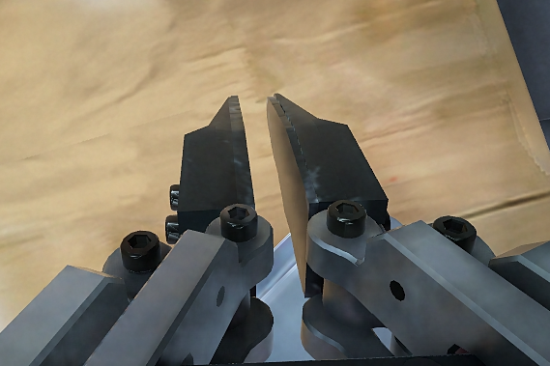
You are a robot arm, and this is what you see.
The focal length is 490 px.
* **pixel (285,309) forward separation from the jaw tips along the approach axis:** 7.3 cm
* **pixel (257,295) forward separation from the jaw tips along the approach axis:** 4.7 cm
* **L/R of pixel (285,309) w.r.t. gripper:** right
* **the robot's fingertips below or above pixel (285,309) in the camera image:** above
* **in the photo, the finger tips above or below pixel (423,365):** above
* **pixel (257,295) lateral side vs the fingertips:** right
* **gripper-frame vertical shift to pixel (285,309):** down: 15.9 cm
